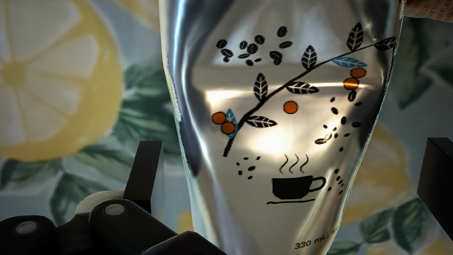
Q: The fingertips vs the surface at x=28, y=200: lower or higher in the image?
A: In the image, the fingertips appear higher than the surface at x=28, y=200.
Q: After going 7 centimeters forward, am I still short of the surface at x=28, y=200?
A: nope
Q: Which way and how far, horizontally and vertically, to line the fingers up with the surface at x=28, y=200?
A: It needs 11.0 centimeters to the left and 4.4 centimeters down.
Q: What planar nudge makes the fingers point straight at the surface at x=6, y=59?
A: Shift 10.4 centimeters to the left and 2.4 centimeters up.
